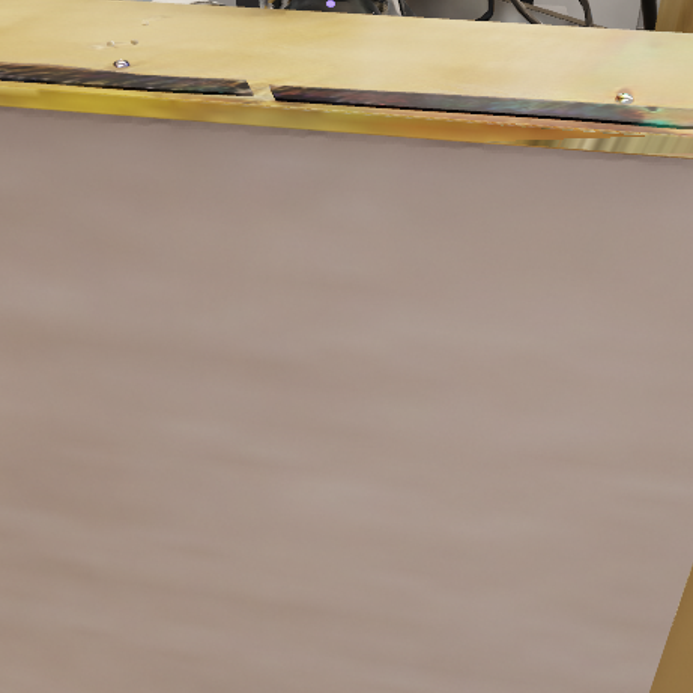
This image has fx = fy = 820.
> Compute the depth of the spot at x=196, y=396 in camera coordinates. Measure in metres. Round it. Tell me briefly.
Approximately 0.42 m.
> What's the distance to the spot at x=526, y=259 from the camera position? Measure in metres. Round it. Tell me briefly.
Somewhere near 0.34 m.
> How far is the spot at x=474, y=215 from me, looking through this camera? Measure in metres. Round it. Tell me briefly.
0.34 m from the camera.
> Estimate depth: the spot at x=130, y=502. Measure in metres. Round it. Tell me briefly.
0.48 m.
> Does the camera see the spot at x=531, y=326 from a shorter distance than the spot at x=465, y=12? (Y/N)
Y
